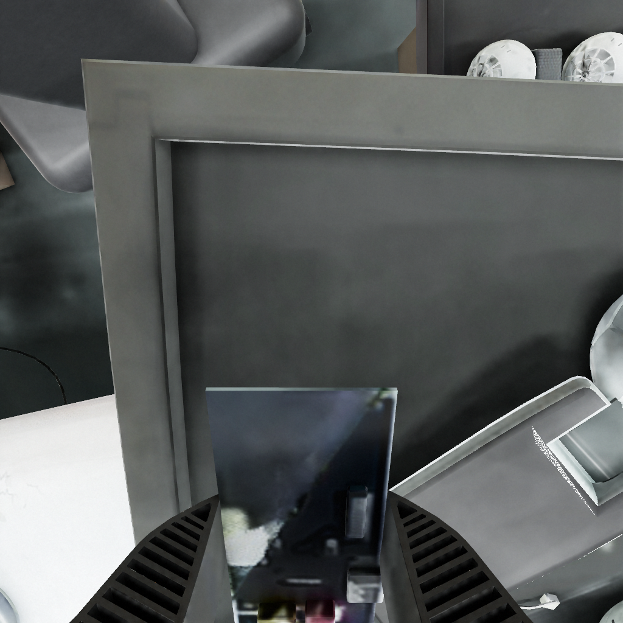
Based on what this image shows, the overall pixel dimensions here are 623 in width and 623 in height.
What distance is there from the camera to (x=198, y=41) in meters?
0.605

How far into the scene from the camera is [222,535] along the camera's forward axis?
0.113 m

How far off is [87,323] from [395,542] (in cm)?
106.6

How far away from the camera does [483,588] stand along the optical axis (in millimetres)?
88

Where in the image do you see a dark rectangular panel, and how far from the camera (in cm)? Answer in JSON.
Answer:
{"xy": [310, 549], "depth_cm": 11.6}

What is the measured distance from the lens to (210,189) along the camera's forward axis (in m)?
0.143

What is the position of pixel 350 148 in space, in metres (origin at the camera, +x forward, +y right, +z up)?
(0.139, 0.012, 0.052)

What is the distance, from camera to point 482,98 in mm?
121

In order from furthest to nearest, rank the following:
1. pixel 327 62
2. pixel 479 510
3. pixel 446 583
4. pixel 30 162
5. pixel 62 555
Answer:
1. pixel 30 162
2. pixel 327 62
3. pixel 62 555
4. pixel 479 510
5. pixel 446 583

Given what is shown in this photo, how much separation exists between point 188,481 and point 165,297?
85mm

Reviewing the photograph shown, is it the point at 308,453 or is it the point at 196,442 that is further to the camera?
the point at 196,442

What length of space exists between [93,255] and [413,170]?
0.972m

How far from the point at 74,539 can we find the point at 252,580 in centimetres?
22.9

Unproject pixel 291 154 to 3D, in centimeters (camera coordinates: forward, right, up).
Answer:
(14.0, -0.7, 5.0)

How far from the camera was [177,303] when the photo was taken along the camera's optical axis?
155mm

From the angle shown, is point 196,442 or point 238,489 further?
point 196,442

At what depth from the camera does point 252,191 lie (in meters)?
0.144

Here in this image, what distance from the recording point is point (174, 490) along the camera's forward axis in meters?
0.163
